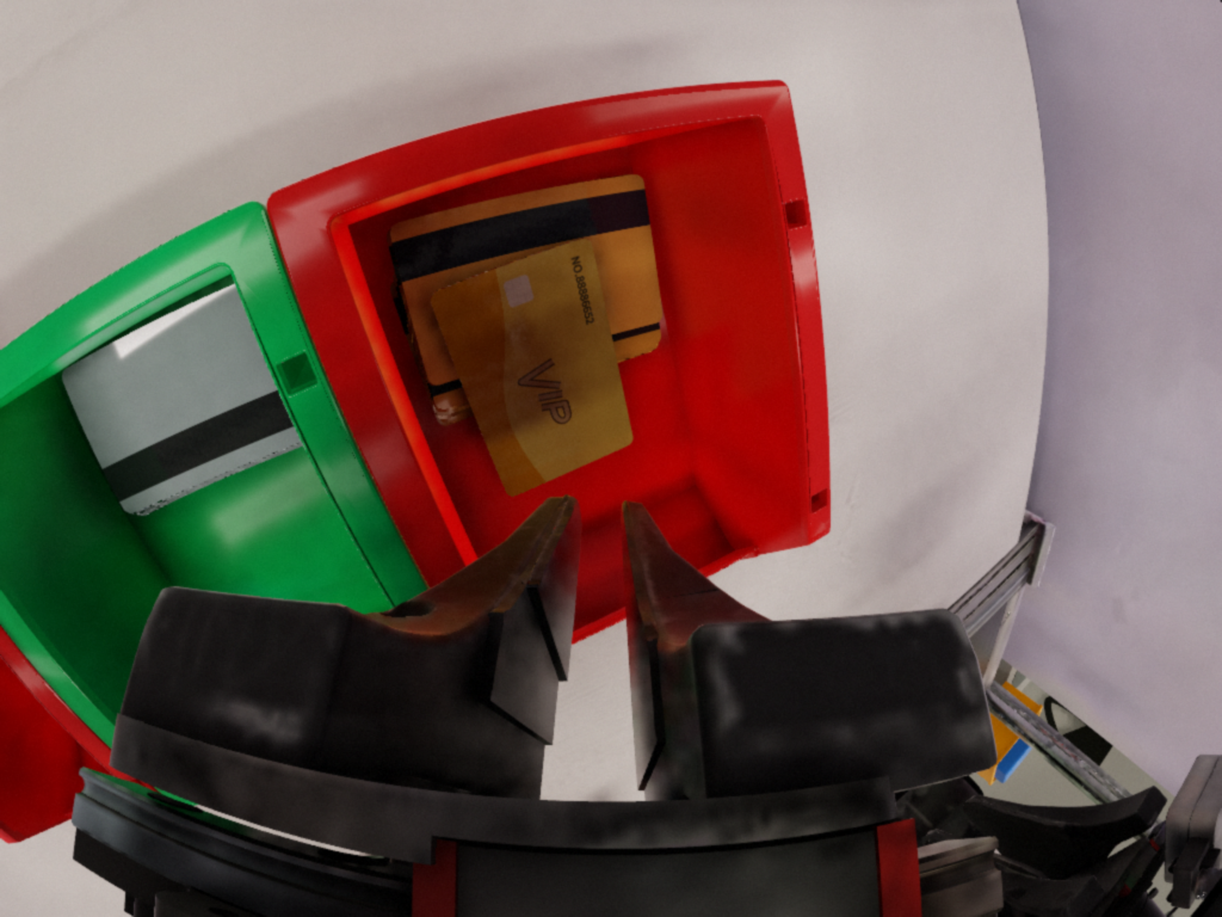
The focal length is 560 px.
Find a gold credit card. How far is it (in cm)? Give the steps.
Position in the image: (519, 356)
Opposite edges: (466, 396), (613, 341)
Span in pixels = sqrt((613 - 466)**2 + (396 - 341)**2) = 157 px
Physical span ~ 5.4 cm
Depth = focal length * physical span / span in pixels = 560 * 5.4 / 157 = 19.3 cm
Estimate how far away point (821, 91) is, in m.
0.197
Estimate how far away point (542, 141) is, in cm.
9.8
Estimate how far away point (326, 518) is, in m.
0.185
